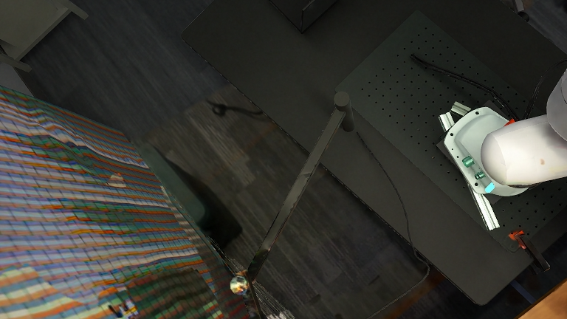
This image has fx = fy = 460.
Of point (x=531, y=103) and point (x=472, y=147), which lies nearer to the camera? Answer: point (x=531, y=103)
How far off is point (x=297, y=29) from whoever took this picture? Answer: approx. 128.4 cm
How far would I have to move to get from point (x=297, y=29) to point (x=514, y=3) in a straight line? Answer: approx. 107.4 cm
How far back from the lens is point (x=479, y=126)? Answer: approx. 106.1 cm
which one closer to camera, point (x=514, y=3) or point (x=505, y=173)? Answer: point (x=505, y=173)
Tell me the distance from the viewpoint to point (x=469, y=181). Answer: approx. 111.0 cm
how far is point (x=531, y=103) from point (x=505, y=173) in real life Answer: approx. 15.5 cm
